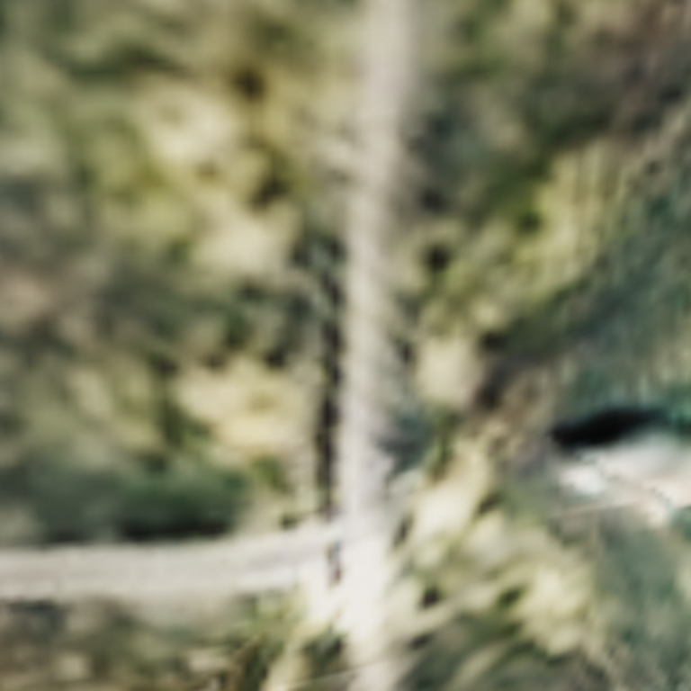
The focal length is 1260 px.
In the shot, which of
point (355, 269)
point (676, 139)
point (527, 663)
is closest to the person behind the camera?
point (355, 269)

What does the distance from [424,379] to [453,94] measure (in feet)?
0.201

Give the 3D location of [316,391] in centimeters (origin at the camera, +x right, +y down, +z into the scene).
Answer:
(-0.6, 1.0, 26.1)

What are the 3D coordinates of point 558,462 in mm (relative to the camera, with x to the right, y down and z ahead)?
(50, 27, 293)

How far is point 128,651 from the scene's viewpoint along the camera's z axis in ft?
0.912

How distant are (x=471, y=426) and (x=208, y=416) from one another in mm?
61

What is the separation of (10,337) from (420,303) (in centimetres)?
8.2

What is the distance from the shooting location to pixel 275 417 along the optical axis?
0.261 metres

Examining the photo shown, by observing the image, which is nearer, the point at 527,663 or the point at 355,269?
the point at 355,269

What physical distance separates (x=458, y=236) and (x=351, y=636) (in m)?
0.098

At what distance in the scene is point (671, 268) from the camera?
0.949 ft

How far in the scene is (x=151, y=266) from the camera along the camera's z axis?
241 mm

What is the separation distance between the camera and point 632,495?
301 mm

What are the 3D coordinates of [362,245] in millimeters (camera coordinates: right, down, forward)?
(3, -20, 249)

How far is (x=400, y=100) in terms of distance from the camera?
0.239 metres

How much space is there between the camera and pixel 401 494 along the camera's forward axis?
279mm

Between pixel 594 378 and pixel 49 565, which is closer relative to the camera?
pixel 49 565

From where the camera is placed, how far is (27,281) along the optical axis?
23.7cm

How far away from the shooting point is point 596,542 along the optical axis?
0.302 metres

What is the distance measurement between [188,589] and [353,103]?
4.35 inches

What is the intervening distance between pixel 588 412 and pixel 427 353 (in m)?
0.050

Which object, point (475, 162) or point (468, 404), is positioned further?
point (468, 404)

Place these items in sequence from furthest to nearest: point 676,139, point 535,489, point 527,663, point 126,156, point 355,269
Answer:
point 527,663
point 535,489
point 676,139
point 355,269
point 126,156
